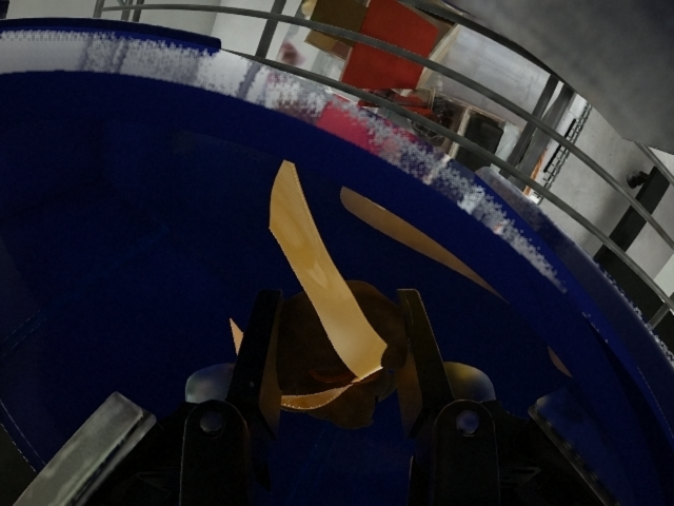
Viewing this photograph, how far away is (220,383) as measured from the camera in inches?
2.31

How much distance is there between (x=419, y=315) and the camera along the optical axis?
73 millimetres

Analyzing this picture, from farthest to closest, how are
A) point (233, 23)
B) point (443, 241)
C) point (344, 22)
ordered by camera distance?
point (233, 23) → point (344, 22) → point (443, 241)

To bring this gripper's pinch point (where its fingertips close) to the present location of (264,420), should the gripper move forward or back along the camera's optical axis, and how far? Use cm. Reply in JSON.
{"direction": "back", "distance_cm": 3.4}

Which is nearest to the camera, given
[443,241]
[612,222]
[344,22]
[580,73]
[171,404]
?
[443,241]

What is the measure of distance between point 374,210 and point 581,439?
86 mm

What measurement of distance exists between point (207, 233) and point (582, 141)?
909 millimetres

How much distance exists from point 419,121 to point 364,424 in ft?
0.328

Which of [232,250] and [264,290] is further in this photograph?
[232,250]

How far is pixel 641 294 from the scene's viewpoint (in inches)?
16.24

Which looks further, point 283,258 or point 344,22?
point 344,22

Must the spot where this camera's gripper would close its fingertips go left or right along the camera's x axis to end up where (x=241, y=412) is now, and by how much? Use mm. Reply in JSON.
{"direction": "left", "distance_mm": 20}

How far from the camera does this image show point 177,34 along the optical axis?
7.1 cm

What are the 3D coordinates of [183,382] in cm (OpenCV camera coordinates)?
(-5.8, 4.9, 9.6)

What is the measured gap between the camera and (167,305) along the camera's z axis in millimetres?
116

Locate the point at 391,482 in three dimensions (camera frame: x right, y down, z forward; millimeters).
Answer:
(22, 93, 96)

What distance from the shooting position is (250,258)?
0.432ft

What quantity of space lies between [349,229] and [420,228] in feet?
0.299

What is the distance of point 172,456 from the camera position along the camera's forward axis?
0.139 feet

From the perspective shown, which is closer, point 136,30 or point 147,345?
point 136,30

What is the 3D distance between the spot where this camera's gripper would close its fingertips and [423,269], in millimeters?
37

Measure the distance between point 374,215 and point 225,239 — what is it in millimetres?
73

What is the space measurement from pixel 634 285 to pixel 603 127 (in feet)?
1.417

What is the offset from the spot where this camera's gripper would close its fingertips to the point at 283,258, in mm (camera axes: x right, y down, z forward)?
(-23, -16, 35)

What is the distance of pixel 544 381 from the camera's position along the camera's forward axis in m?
0.107

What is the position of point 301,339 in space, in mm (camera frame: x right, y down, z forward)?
(-9, 23, 76)

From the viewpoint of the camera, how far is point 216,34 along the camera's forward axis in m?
0.780
